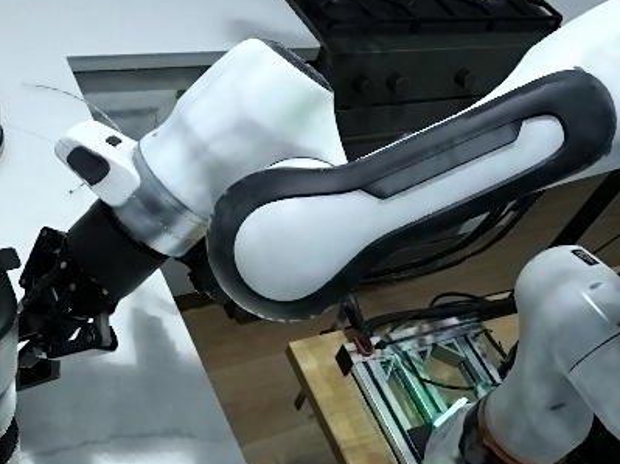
**Question:** Find the distance between the spot at pixel (x=544, y=75) and the camera.
**Answer:** 0.416 m

**Question:** Find the distance between the spot at pixel (x=586, y=118) and the camera.
**Answer:** 0.404 m

**Question:** Find the distance between the spot at pixel (x=505, y=73) and the camera.
**Answer:** 1.672 m

**Question:** Find the distance between the spot at pixel (x=426, y=45) and the camera.
**Answer:** 1.488 m

**Question:** Find the distance between the spot at pixel (x=3, y=76) and the camera.
**Answer:** 1.014 m

